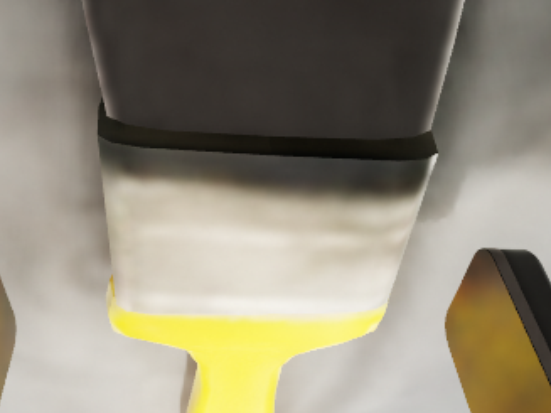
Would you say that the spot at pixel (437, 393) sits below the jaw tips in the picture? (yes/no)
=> yes
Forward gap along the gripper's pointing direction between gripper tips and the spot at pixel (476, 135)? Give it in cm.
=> 0.9 centimeters
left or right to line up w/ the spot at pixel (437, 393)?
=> right
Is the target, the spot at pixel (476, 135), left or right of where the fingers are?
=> right
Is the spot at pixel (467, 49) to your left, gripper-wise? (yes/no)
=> no
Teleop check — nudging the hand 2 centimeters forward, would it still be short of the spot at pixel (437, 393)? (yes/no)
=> no
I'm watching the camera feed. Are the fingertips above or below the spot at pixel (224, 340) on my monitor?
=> above
